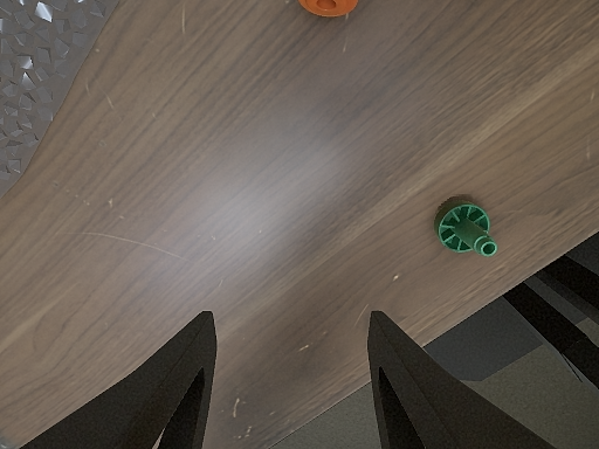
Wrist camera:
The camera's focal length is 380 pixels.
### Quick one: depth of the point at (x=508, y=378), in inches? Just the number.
54.4

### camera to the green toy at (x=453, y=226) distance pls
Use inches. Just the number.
9.9

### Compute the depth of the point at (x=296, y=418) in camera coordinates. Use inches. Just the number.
12.8

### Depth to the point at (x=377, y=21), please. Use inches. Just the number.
8.9

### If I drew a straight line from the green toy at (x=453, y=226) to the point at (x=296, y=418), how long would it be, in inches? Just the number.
8.2

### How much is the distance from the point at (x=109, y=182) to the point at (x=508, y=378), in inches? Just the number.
61.0

